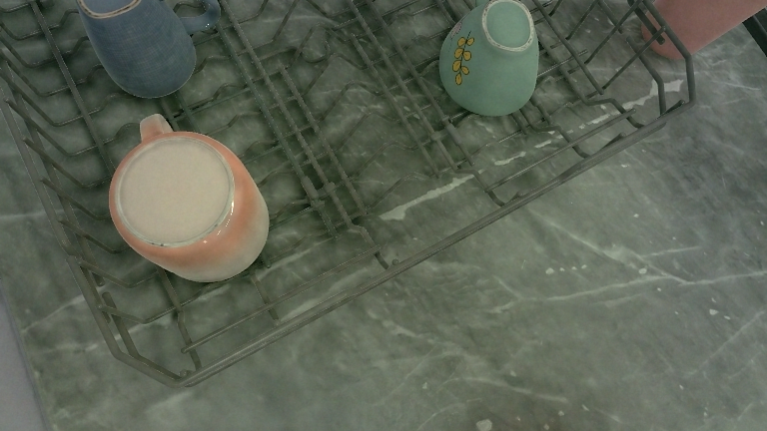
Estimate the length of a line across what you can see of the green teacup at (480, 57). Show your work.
True size ≈ 8.3 cm
Endpoints: (439, 57), (538, 57)
Apparent size = 538 − 439 = 99 px
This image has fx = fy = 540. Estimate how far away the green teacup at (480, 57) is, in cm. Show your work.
Distance = focal length × true size ÷ apparent size = 540 × 8.3 ÷ 99 = 45.3 cm
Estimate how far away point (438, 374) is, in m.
0.411
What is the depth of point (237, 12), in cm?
47.8
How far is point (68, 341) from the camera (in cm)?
38.4
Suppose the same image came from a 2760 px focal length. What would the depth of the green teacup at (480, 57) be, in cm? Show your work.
Distance = focal length × true size ÷ apparent size = 2760 × 8.3 ÷ 99 = 231.4 cm
